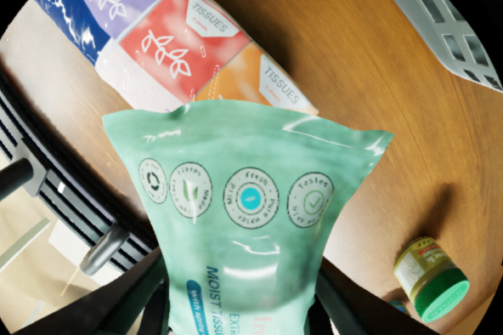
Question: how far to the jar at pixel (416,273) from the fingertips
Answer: About 224mm.

